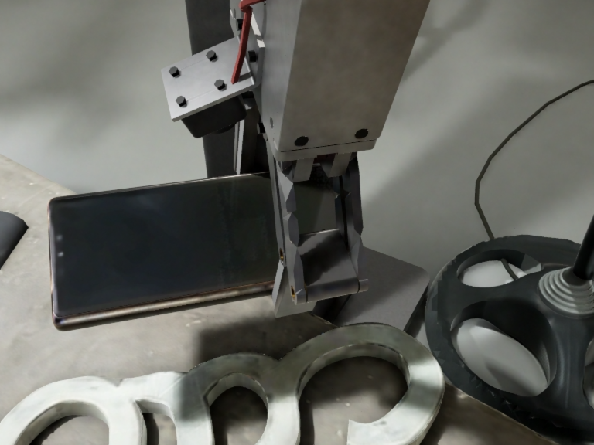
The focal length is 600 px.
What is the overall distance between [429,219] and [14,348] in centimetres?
105.2

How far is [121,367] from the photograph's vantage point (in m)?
0.39

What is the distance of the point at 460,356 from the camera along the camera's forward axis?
3.449 ft

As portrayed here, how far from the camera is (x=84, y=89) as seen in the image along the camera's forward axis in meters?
1.78

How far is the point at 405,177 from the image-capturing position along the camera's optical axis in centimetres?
145.1

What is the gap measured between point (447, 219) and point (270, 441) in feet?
3.49

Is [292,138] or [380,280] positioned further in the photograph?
[380,280]

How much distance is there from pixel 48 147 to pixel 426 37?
1.29 meters

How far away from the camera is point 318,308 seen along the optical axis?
99.7cm

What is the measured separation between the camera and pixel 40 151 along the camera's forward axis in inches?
60.41

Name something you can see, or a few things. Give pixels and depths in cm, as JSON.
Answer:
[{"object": "black phone", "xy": [151, 276], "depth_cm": 30.6}]

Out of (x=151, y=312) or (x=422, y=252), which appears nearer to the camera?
(x=151, y=312)

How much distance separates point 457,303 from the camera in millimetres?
1093

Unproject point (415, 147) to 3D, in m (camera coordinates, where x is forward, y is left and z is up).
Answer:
(1.547, -0.308, 0.193)

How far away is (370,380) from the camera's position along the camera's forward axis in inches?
15.07

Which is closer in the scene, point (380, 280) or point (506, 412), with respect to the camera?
point (506, 412)

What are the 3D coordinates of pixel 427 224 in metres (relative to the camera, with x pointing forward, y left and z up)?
(1.319, -0.288, -0.004)

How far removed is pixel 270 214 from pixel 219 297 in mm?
58
